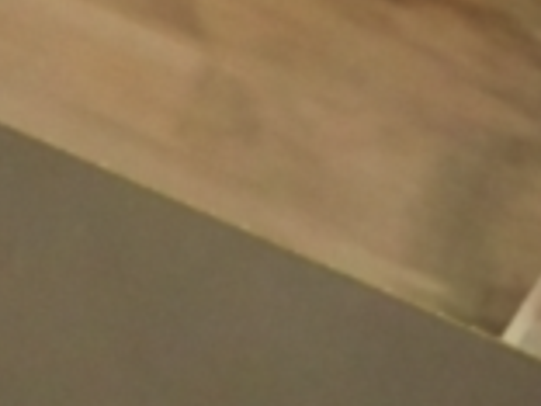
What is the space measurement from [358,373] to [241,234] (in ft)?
0.165

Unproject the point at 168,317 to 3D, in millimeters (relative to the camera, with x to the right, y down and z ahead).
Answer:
(-27, 30, 485)

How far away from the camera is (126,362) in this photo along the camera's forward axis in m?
0.473

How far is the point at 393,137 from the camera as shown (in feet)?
5.983

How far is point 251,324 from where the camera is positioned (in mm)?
491

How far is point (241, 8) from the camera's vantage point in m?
1.869

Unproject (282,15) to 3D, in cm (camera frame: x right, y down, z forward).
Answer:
(1.2, -18.8, 188.0)

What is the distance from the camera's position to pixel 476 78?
1.906 meters

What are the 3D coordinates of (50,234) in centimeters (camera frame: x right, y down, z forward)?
(-5.8, 0.8, 49.0)

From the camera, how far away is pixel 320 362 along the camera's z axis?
49.0cm

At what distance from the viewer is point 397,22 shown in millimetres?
1922

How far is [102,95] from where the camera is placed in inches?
68.80

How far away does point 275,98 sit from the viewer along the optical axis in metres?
1.809
